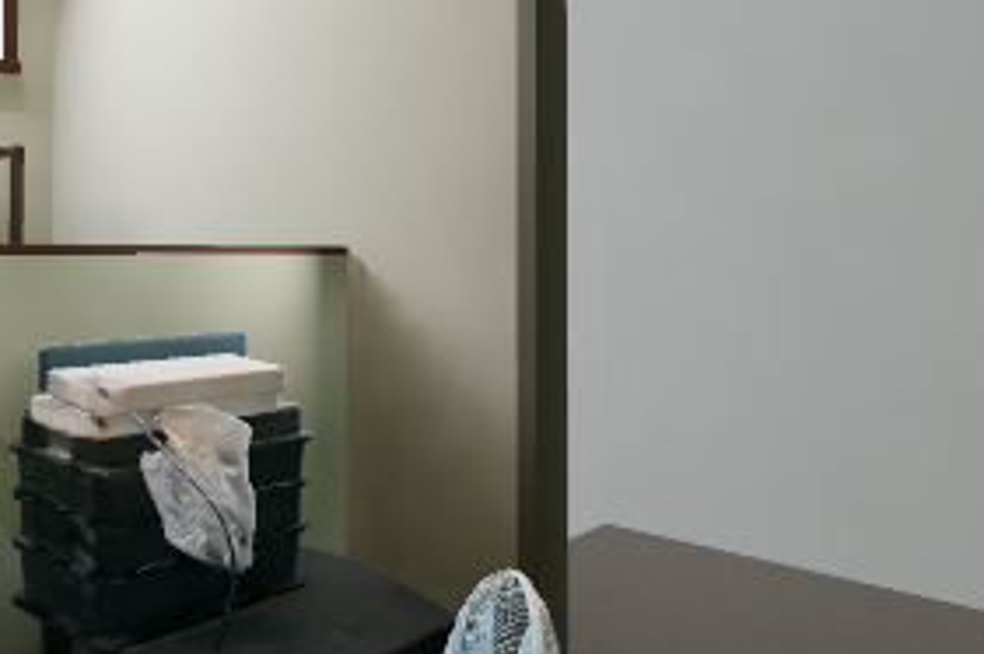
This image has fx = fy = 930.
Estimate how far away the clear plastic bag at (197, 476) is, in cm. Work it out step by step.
Actual size ≈ 21.7 cm
Edge pixels: (197, 406), (197, 559)
Apparent size = 559 - 406 = 153 px
Depth = focal length * actual size / apparent size = 930 * 21.7 / 153 = 131.9 cm
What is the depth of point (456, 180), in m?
2.025
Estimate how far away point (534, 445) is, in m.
1.855
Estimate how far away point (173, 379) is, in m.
1.404
